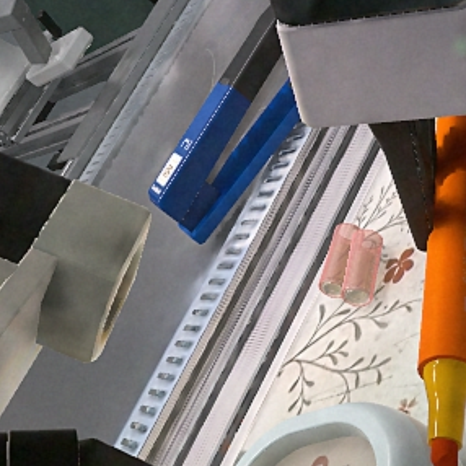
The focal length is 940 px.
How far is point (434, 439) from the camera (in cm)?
21.0
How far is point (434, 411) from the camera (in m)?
0.213
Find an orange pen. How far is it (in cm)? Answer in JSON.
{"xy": [465, 254], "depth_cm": 23.6}
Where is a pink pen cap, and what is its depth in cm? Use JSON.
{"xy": [364, 251], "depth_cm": 43.9}
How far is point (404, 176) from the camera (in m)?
0.237
